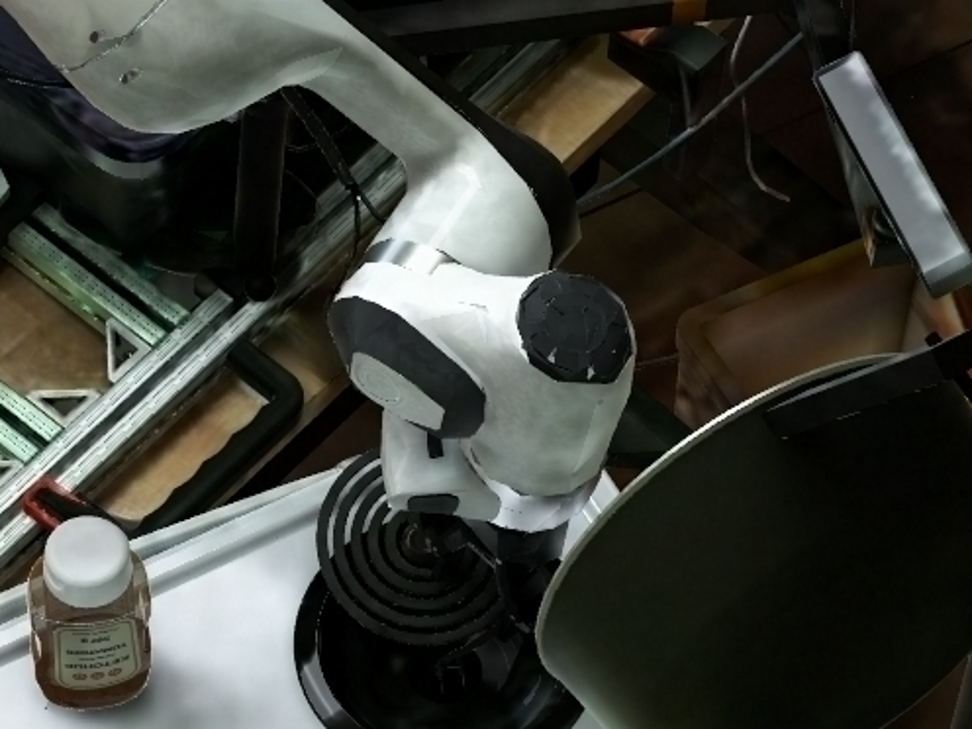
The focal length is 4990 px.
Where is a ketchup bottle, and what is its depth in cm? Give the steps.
Position in the image: (87, 637)
Edge pixels: (31, 634), (148, 626)
Apparent size = √((148 - 31)² + (634 - 626)²) = 117 px
Actual size ≈ 7.2 cm
Depth = focal length · actual size / apparent size = 4990 · 7.2 / 117 = 307.1 cm
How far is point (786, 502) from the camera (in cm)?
211.5
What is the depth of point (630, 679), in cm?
215.2
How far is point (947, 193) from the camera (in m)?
4.41
